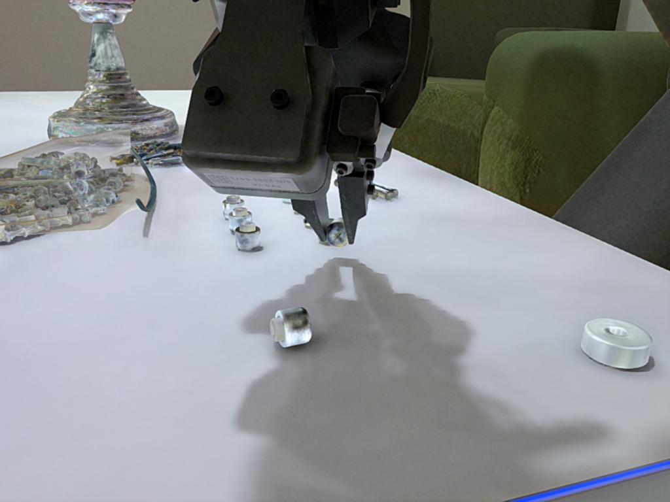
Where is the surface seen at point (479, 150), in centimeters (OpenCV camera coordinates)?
(37.5, -26.1, 141.9)

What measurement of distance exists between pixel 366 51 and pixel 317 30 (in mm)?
30

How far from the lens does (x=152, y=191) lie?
17.05 inches

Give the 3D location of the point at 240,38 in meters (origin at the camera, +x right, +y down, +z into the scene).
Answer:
(-0.028, -0.063, 0.163)

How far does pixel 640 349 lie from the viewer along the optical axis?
0.207 metres

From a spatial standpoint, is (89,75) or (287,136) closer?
(287,136)

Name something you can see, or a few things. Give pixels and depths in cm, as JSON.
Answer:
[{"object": "short grey cylinder", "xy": [637, 342], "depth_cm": 21.0}, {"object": "short silver cylinder", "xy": [296, 335], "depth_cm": 21.6}]

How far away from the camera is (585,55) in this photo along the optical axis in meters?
1.159

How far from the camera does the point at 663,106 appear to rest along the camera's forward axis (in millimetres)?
679

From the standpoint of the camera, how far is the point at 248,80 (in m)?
0.159

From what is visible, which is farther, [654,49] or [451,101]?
[451,101]

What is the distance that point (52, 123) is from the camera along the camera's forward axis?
2.159ft

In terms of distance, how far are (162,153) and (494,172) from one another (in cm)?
101.8

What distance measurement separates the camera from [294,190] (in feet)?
0.551

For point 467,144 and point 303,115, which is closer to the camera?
point 303,115

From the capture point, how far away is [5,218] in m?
0.337

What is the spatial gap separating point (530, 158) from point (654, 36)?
0.347 metres

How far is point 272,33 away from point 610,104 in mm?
1195
